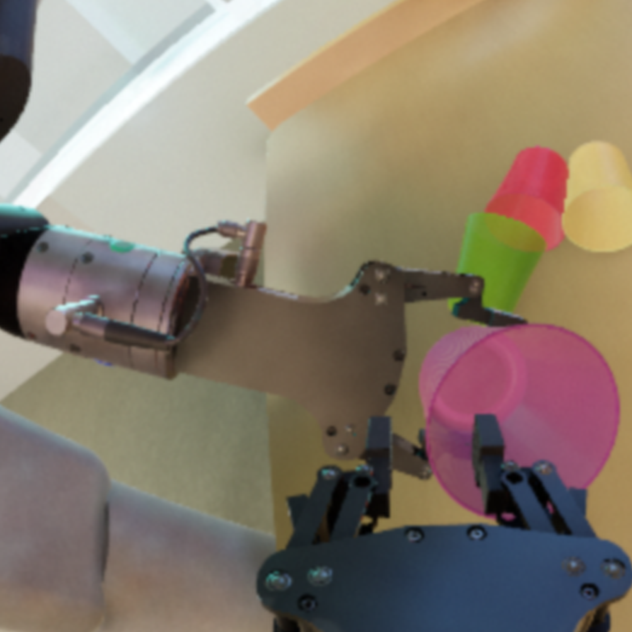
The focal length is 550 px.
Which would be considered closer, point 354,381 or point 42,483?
point 354,381

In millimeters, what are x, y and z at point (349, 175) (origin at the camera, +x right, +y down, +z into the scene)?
(43, -187, 714)

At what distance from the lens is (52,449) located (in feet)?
1.361

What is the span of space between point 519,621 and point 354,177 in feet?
2.142

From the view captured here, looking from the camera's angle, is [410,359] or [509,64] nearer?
[410,359]

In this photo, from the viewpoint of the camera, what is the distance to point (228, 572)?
499 millimetres

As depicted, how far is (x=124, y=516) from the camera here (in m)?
0.440

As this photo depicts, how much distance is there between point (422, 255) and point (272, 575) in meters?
0.469

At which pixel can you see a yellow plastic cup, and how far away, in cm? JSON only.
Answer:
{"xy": [594, 219], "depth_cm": 43.8}

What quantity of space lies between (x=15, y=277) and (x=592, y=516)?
374 millimetres

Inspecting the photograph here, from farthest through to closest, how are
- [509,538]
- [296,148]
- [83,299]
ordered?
[296,148] → [83,299] → [509,538]

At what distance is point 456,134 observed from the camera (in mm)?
623

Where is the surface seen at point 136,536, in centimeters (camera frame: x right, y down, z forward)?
(-16.1, 18.8, 43.6)

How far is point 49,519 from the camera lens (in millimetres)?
380

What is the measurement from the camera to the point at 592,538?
0.116 meters

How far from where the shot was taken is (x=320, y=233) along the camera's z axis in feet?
2.252

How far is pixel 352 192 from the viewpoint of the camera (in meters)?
0.690

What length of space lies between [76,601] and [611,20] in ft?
2.768
